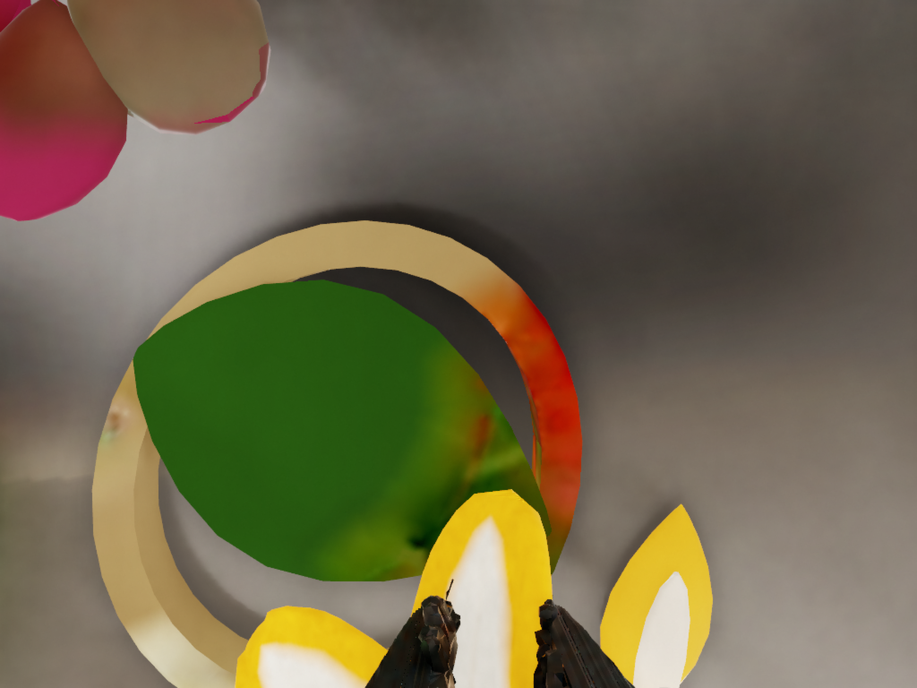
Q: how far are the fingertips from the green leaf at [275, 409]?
Distance is 5.4 centimetres.

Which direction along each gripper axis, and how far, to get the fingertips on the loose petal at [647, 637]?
Go 3.1 centimetres right, 3.5 centimetres down and 3.9 centimetres forward.

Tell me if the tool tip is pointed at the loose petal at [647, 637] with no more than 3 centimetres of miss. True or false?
false

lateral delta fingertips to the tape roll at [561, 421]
From here, 1.4 centimetres right.

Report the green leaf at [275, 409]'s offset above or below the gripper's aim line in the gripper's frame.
Move 1.1 centimetres up.

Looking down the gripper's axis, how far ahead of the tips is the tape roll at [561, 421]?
The tape roll at [561, 421] is 4.4 centimetres ahead.

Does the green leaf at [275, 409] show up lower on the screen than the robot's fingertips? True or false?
False.

